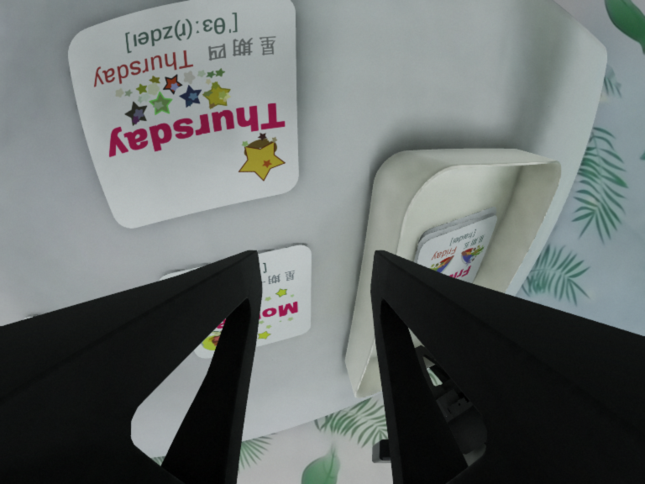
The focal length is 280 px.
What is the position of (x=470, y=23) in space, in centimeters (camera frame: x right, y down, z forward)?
(9.0, -13.2, 11.9)

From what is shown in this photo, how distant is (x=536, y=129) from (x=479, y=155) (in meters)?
0.119

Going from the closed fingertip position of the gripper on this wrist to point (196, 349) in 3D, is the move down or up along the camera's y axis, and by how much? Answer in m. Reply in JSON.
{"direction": "down", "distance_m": 0.077}

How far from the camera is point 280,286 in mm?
188

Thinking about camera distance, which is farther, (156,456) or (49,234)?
(156,456)

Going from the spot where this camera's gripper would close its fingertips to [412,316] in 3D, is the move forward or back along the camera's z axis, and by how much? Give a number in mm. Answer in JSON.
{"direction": "back", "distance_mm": 36}

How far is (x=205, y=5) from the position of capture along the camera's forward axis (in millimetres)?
78

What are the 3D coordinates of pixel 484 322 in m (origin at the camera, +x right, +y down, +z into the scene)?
(0.017, 0.008, 0.025)

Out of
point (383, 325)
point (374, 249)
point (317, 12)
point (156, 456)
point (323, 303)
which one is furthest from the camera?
point (156, 456)

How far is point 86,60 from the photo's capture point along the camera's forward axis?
2.71 inches

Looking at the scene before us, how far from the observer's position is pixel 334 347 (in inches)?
10.89

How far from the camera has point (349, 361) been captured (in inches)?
10.68

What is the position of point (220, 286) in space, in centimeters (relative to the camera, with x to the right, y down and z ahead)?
(-1.9, 0.8, 4.9)

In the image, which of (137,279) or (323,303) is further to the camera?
(323,303)

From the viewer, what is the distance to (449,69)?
0.136 m

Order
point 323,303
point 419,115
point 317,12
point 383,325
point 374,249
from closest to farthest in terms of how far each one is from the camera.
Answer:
point 383,325
point 317,12
point 419,115
point 374,249
point 323,303

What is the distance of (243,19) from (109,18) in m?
0.057

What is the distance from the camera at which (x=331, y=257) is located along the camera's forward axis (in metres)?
0.193

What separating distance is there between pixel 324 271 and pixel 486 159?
0.132m

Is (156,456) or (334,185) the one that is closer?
(334,185)

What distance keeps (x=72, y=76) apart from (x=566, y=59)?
36.3 cm

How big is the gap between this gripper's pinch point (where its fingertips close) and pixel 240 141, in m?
0.076

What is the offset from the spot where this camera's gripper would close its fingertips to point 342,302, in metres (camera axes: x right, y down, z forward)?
(0.018, 0.042, 0.150)

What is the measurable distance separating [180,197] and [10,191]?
3.96 inches

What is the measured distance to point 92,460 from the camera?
0.046 ft

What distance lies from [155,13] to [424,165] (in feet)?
0.462

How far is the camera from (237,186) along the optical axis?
134mm
